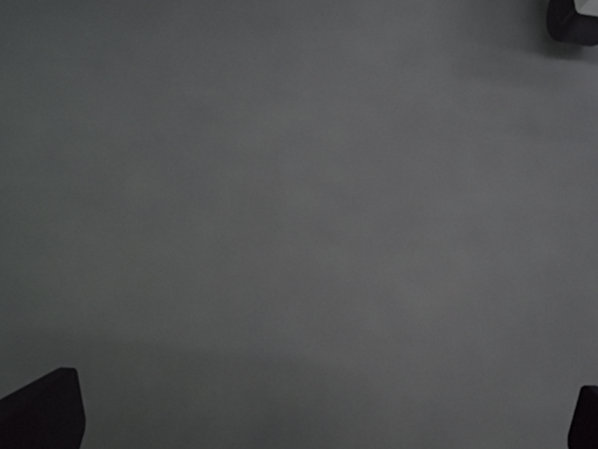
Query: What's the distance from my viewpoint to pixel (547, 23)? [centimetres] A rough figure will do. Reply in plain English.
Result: In camera coordinates, pixel (547, 23) has a depth of 38cm.
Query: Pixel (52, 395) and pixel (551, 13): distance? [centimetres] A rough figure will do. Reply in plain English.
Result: The segment joining pixel (52, 395) and pixel (551, 13) has a length of 37cm.
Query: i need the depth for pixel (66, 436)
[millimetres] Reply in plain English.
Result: From the lens, pixel (66, 436) is about 111mm away.
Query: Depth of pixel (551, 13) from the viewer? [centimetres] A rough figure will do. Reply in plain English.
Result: Relative to the camera, pixel (551, 13) sits at a depth of 38cm.
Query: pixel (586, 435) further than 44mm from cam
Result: yes
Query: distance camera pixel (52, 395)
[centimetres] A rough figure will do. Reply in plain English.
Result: Pixel (52, 395) sits 10cm from the camera.
